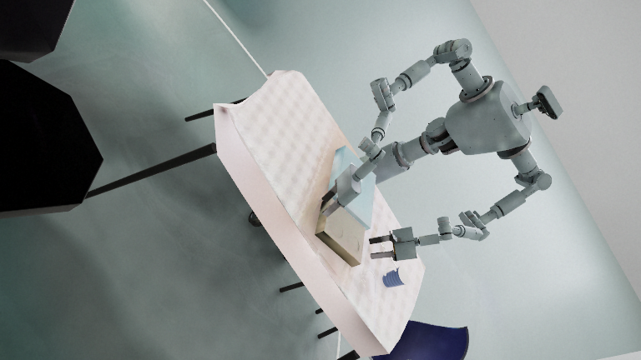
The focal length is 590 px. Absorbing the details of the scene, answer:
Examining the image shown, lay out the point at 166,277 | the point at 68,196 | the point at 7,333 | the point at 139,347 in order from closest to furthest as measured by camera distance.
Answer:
the point at 68,196, the point at 7,333, the point at 139,347, the point at 166,277

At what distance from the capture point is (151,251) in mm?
2643

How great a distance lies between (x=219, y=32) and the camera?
12.009 feet

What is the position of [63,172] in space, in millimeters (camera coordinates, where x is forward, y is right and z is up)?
(1879, -813, 22)

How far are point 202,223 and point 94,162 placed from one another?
3.281 feet

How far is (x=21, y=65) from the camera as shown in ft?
8.143

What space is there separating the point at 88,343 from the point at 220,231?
36.61 inches

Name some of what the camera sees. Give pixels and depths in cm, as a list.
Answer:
- blue mug (399, 279): 251.3 cm

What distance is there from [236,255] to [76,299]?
92.4 centimetres

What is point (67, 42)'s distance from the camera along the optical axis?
8.911 feet

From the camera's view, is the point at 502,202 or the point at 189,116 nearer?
the point at 502,202

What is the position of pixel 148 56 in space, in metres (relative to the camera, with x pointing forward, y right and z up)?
(3.095, -0.899, 0.647)

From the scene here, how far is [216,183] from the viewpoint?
10.285ft

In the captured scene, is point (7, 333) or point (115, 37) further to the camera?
point (115, 37)

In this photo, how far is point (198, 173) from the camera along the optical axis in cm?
305.6

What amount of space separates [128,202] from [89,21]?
0.933m

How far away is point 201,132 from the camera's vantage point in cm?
319.5

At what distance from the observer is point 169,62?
3.208m
